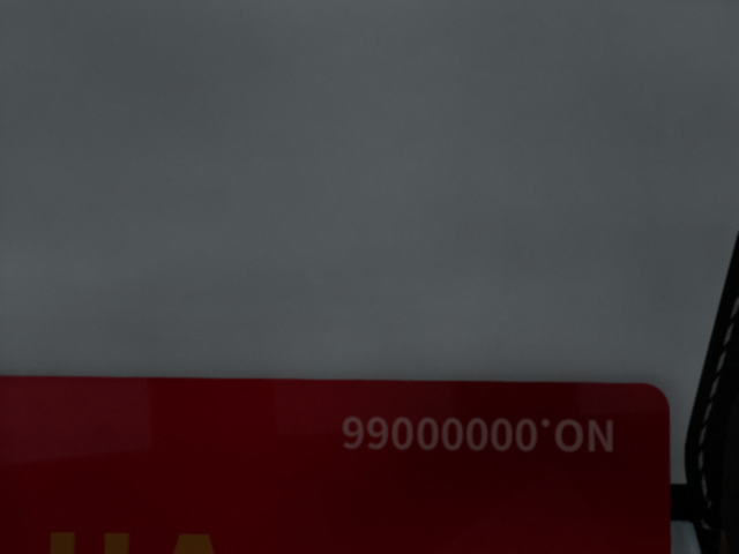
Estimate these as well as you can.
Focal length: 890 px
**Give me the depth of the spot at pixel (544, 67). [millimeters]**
It's 78 mm away.

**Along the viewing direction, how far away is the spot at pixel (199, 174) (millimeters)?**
Around 85 mm.

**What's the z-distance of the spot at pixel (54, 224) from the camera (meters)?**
Maybe 0.088 m.

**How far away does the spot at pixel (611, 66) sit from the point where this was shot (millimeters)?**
I'd estimate 78 mm.

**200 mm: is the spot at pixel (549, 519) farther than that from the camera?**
No.

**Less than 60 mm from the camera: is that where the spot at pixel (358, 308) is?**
No.

